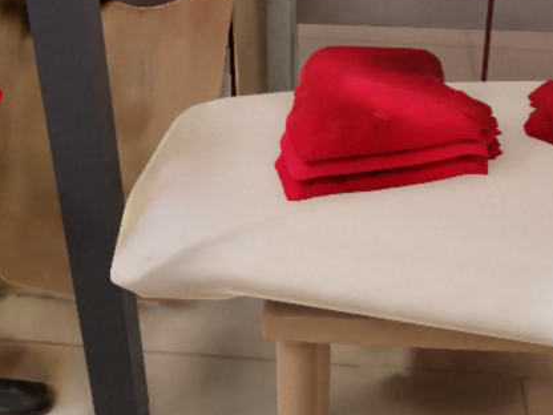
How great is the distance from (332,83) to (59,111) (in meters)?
0.276

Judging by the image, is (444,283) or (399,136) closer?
(444,283)

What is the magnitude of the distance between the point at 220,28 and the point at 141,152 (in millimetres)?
206

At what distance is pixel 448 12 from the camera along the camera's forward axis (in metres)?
1.446

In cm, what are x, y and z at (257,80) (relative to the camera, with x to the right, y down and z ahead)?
(-2.8, -18.7, 145.5)

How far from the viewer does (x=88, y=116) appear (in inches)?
37.63

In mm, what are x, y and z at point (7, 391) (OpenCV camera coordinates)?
(-337, 230, 1250)

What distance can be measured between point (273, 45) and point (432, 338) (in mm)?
733

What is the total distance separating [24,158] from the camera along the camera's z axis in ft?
4.393

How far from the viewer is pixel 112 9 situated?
1207 millimetres

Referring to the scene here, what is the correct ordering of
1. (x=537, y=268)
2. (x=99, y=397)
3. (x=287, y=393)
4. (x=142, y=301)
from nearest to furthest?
1. (x=537, y=268)
2. (x=287, y=393)
3. (x=99, y=397)
4. (x=142, y=301)

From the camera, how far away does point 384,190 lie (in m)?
0.784

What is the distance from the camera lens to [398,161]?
2.568ft

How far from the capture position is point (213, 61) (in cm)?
124.5

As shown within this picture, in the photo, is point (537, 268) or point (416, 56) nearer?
point (537, 268)

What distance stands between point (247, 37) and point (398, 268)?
2.240ft

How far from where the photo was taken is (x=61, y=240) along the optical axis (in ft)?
4.596
